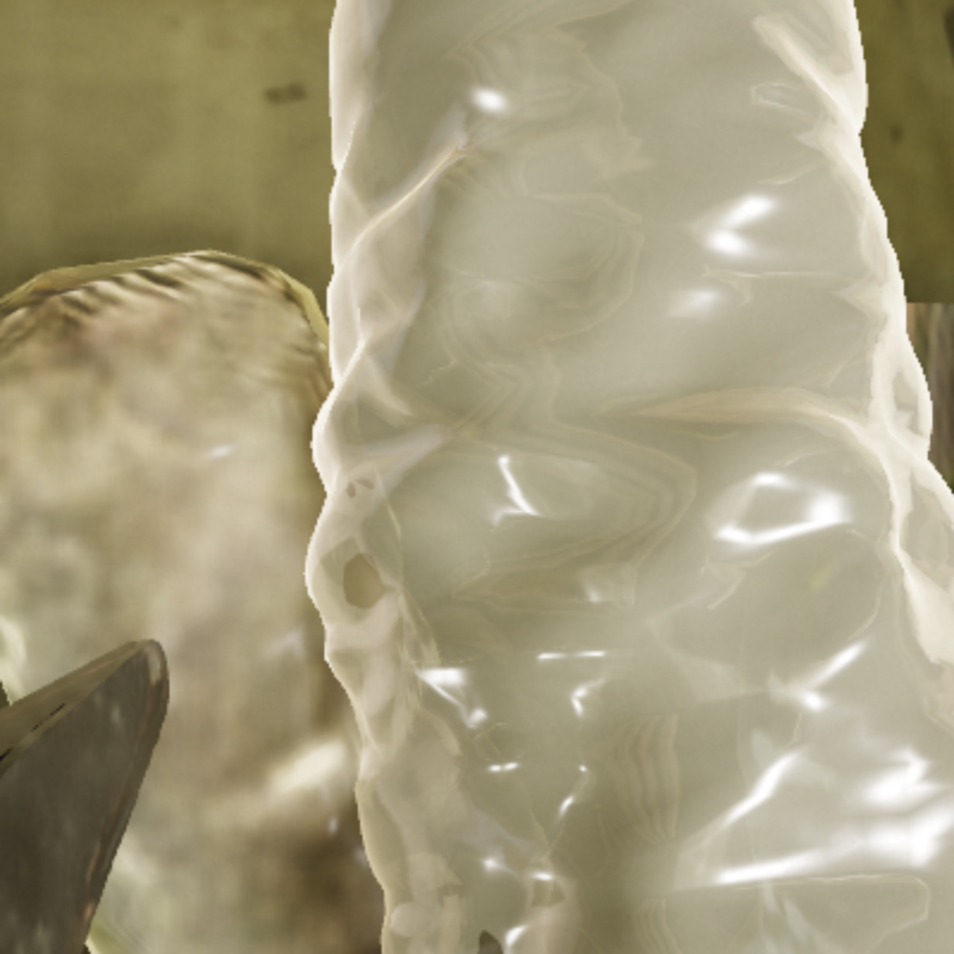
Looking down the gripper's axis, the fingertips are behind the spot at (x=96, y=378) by 0.022 meters.
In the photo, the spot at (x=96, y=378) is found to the left of the gripper.
